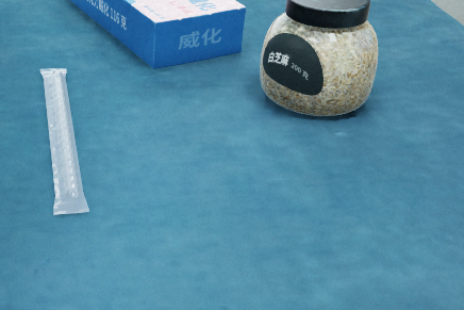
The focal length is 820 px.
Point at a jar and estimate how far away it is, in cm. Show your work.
Position in the image: (287, 67)
Edges: (260, 59), (375, 71)
Span in pixels = √((375 − 260)² + (71 − 59)²) = 116 px
Physical span ≈ 9.3 cm
Distance = focal length × physical span ÷ span in pixels = 820 × 9.3 ÷ 116 = 65.7 cm
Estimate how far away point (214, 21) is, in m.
0.75
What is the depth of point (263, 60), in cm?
68.3
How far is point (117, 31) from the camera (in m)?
0.80
